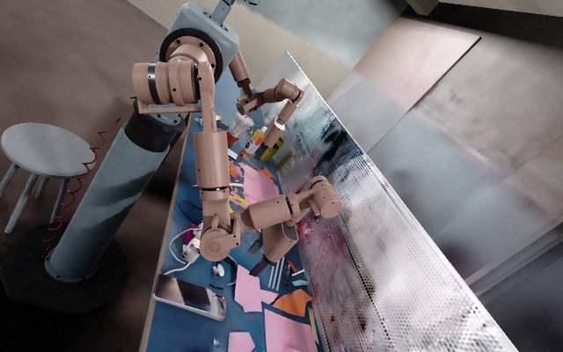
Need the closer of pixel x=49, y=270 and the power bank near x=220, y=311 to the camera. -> The power bank near x=220, y=311
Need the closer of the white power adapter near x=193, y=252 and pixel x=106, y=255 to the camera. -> The white power adapter near x=193, y=252
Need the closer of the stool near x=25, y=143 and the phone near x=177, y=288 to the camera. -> The phone
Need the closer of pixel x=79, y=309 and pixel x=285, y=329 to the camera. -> Pixel x=285, y=329
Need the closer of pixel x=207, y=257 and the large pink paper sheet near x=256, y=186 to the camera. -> Pixel x=207, y=257
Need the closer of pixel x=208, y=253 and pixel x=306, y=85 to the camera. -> Pixel x=208, y=253
